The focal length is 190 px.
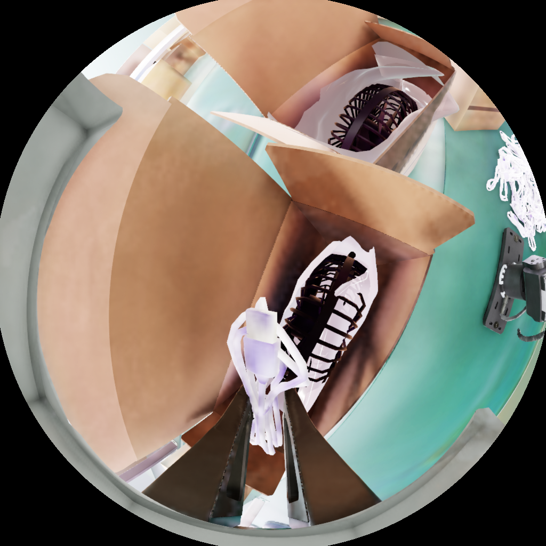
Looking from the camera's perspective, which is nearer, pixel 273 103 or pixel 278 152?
pixel 278 152

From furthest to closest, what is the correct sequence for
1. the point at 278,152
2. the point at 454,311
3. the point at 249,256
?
the point at 454,311 > the point at 249,256 > the point at 278,152

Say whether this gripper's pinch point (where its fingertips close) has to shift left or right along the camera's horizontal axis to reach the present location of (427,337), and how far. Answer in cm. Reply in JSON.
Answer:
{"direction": "right", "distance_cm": 27.7}

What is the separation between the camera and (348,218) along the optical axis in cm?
9.5

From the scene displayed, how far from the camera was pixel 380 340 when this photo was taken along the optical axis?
0.113 meters

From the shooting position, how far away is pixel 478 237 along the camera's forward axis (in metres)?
0.202

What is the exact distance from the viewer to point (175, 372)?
0.076 meters

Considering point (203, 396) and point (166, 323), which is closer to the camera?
point (166, 323)

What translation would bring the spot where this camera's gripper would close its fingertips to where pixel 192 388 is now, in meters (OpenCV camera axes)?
(-0.046, 0.008, 0.008)

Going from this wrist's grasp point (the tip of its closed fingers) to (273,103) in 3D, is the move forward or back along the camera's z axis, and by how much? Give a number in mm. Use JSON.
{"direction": "forward", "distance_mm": 17}

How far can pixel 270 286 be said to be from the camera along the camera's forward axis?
0.453 feet

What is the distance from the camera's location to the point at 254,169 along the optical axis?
0.070 m

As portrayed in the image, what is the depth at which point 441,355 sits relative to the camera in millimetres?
233

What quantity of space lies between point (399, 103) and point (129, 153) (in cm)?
20.3

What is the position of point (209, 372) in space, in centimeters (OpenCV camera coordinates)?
(-4.0, 6.3, 10.6)

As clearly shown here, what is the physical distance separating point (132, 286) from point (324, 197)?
0.085 m

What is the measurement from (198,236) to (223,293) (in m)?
0.035

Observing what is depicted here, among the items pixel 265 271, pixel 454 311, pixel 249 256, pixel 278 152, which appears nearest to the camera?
pixel 278 152

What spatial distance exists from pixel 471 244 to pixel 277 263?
1.202 feet

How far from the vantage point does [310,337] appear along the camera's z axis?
131 mm

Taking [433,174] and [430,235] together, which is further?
[433,174]

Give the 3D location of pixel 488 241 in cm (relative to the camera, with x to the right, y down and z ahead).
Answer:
(40.5, -6.0, 19.1)

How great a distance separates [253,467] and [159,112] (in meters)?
0.190

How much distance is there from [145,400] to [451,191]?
470mm

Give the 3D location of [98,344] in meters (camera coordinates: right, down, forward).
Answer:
(-0.052, 0.021, 0.038)

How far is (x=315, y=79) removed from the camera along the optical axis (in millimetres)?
100

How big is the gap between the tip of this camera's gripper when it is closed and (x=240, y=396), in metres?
0.020
